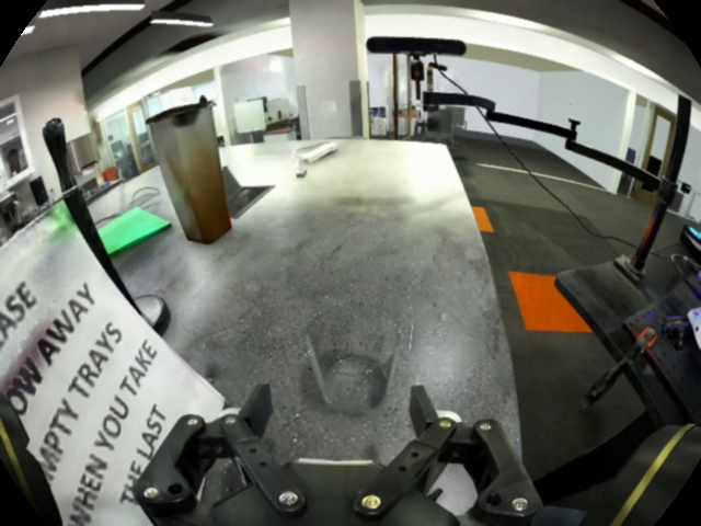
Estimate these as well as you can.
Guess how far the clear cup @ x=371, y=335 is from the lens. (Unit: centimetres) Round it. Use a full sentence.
The clear cup @ x=371, y=335 sits 28 centimetres from the camera.
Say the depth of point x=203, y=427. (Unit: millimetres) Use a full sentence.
The camera is separated from point x=203, y=427 by 99 millimetres.
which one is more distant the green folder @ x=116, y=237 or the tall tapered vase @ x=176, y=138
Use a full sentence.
Ranking the green folder @ x=116, y=237 and the tall tapered vase @ x=176, y=138 by depth, the farther comes out as the green folder.
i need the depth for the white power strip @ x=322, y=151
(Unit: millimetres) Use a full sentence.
Relative to the camera, the white power strip @ x=322, y=151 sits at a depth of 1054 millimetres.
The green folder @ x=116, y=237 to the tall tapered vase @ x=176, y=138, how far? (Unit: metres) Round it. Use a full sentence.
The distance of the green folder @ x=116, y=237 from the tall tapered vase @ x=176, y=138 is about 0.44 metres.
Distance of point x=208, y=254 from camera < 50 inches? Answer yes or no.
Yes.
